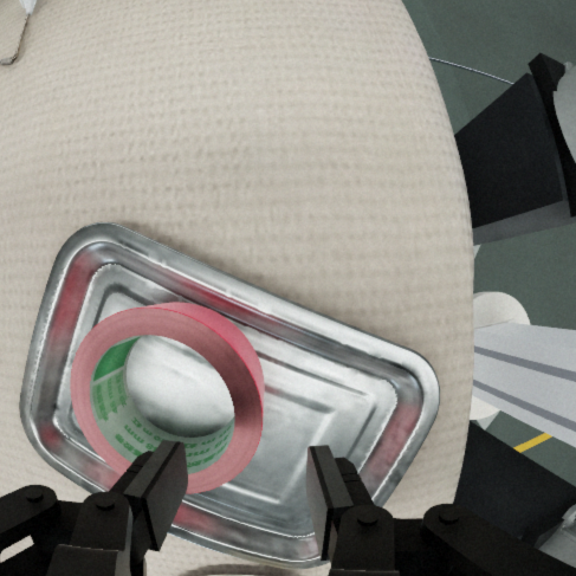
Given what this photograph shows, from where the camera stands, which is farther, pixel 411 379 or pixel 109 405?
pixel 411 379

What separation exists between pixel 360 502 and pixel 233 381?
80 millimetres

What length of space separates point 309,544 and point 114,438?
161mm

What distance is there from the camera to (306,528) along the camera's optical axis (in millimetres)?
185

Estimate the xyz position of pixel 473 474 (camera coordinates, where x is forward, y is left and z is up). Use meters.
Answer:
(0.357, -0.280, -0.287)

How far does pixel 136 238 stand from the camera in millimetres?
160

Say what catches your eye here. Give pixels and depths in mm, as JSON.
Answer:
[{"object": "red tape", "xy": [104, 370], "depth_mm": 144}, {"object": "metal wire rack", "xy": [28, 5], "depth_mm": 149}]

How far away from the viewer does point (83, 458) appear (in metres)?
0.17

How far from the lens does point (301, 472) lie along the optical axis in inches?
7.22

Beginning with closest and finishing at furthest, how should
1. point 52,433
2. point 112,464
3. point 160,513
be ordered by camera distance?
point 160,513
point 112,464
point 52,433

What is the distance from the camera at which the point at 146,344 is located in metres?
0.18

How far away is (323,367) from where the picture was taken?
184 mm

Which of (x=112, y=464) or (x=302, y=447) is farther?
(x=302, y=447)

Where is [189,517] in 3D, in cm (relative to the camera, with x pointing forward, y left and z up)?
(17.2, 6.5, -16.4)

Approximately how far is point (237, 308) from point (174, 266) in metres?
0.04

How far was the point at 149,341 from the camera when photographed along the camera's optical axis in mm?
178

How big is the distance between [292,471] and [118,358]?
131mm

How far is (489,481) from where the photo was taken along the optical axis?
0.33 m
